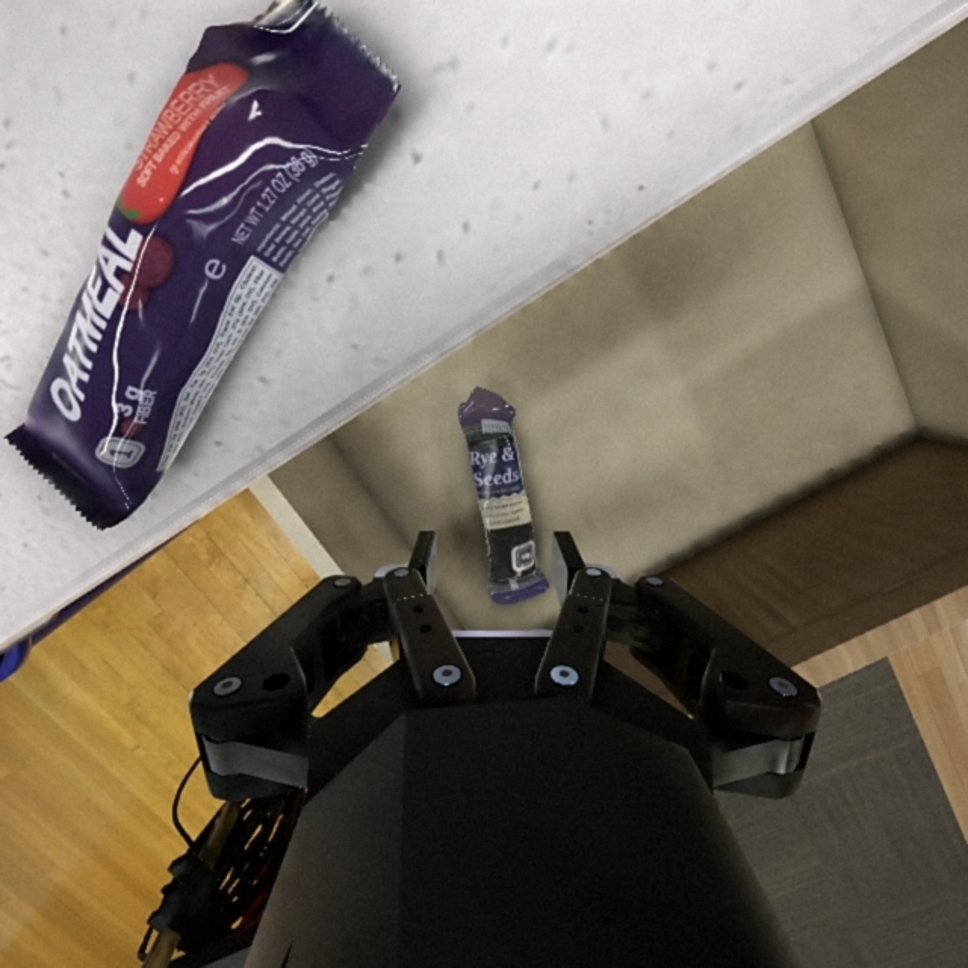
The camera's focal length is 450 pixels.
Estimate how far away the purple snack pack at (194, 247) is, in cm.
12.0
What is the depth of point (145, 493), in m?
0.135
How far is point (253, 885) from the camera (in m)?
0.419
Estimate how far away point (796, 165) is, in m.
0.266
